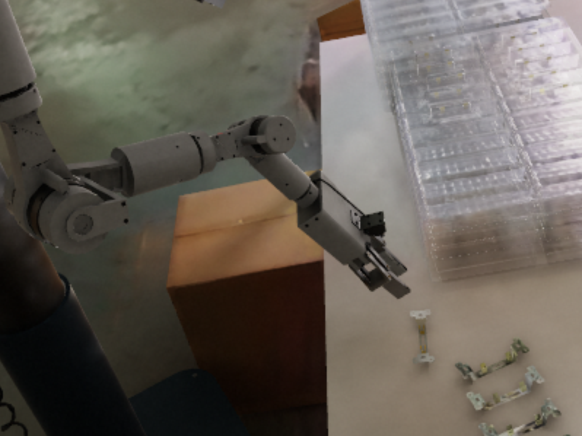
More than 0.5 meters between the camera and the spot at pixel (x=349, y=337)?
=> Yes.
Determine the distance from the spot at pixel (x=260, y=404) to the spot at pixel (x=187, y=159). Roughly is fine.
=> They're about 1.3 meters apart.
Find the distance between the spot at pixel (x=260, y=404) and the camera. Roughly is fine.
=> Looks like 2.1 meters.
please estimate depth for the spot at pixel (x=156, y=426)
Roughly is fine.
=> Maybe 1.9 meters.
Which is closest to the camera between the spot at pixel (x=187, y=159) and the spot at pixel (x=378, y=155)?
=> The spot at pixel (x=187, y=159) is nearer.
